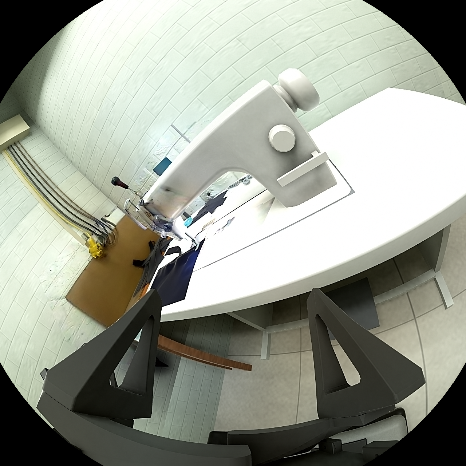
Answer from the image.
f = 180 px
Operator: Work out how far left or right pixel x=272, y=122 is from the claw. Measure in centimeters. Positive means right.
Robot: 5.9
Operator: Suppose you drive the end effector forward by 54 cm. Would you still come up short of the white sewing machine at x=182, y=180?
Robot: no
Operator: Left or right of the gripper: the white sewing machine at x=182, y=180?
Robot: left
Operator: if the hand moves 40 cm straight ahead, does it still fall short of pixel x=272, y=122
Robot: no
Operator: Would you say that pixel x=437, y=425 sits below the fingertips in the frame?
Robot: yes
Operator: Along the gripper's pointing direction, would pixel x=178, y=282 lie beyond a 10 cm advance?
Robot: yes
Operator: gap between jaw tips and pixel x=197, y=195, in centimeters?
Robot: 30.3
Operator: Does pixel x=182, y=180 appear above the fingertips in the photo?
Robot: yes
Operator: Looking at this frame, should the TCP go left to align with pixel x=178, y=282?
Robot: yes
